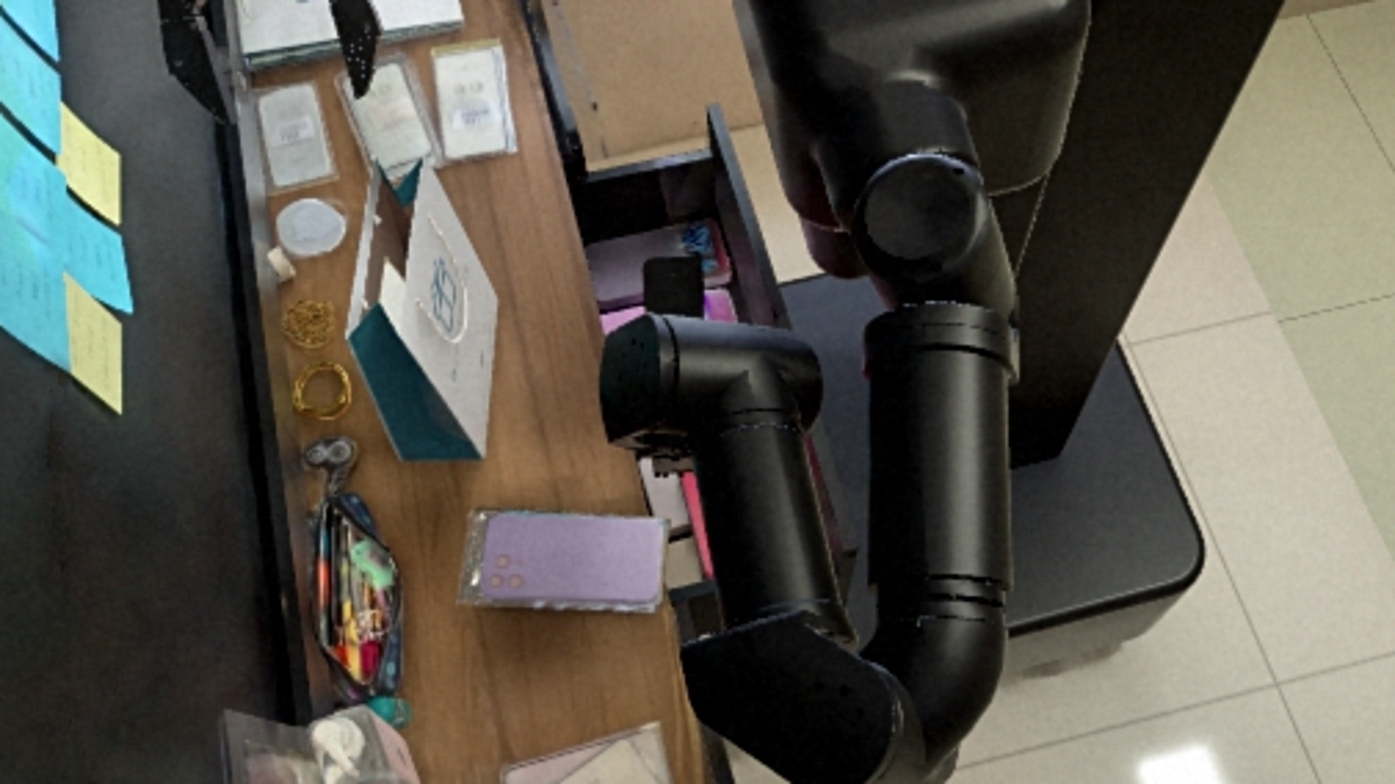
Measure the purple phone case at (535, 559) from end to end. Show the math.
Real size ~ 18.7 cm
Edge pixels: (461, 557), (662, 564)
Apparent size = sqrt((662 - 461)**2 + (564 - 557)**2) = 201 px
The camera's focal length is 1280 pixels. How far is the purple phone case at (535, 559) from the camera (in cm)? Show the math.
Distance = focal length * real size / apparent size = 1280 * 18.7 / 201 = 119.1 cm
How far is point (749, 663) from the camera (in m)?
0.709
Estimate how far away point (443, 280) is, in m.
1.150
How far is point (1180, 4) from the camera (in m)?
0.915
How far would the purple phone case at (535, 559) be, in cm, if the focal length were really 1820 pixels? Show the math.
Distance = focal length * real size / apparent size = 1820 * 18.7 / 201 = 169.3 cm
